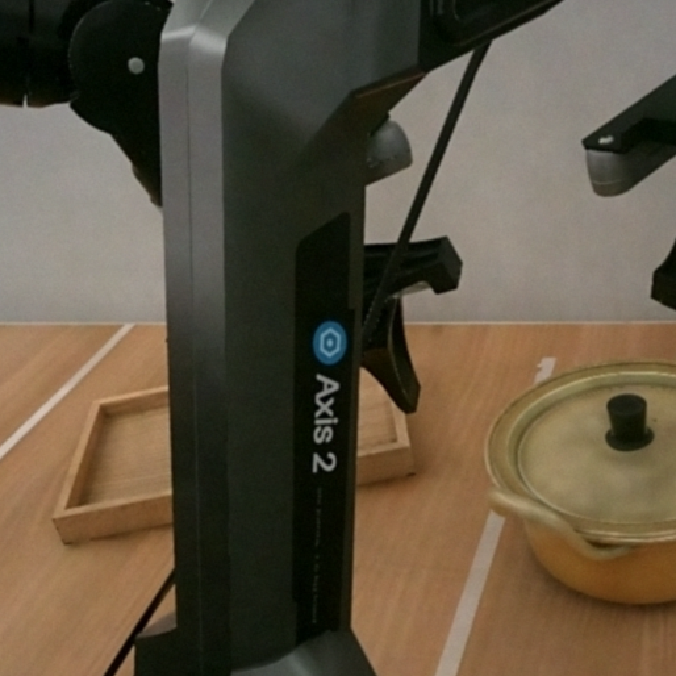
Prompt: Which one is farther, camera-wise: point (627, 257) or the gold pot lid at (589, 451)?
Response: Point (627, 257)

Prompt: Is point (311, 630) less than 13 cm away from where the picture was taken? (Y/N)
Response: N

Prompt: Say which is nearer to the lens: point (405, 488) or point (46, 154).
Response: Point (405, 488)

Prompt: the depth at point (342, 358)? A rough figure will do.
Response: 27 cm

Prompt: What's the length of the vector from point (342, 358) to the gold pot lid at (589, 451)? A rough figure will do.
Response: 31 cm

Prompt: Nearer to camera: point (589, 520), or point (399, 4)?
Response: Point (399, 4)

